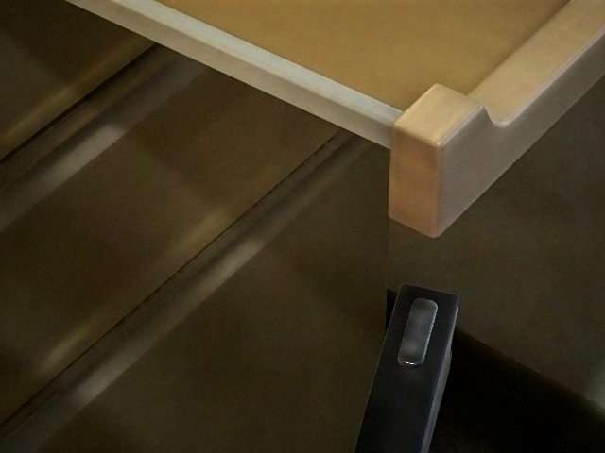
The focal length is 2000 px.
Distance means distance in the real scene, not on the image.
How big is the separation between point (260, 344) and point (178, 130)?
206 mm

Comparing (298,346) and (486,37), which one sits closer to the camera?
(486,37)

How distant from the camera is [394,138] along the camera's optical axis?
0.56 m

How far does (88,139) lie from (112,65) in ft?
0.13

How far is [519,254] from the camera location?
127.9cm

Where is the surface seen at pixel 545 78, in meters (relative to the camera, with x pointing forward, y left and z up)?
(0.601, -0.073, 0.045)

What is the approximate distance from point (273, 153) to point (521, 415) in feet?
1.29

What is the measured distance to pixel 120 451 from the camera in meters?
1.04

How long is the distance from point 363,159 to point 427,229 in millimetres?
559

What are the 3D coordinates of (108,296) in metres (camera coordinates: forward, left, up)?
(0.962, 0.094, -0.034)

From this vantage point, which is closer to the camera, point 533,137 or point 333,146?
point 533,137

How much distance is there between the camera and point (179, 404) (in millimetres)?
1070

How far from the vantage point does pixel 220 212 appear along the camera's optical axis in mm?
1020

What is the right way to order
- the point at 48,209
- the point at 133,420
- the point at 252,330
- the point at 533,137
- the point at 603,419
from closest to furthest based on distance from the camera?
the point at 533,137
the point at 48,209
the point at 133,420
the point at 252,330
the point at 603,419

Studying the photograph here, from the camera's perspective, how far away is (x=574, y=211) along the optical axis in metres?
1.23

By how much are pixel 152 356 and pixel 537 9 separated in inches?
17.34

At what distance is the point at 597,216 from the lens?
121.3 cm

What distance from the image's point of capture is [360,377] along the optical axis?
1257mm

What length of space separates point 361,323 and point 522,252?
0.407 ft

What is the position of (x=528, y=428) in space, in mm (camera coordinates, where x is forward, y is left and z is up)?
(1361, -154, -138)

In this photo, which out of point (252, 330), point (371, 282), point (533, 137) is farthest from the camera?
point (371, 282)

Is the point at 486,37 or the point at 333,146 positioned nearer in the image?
the point at 486,37

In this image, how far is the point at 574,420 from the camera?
1.32 meters
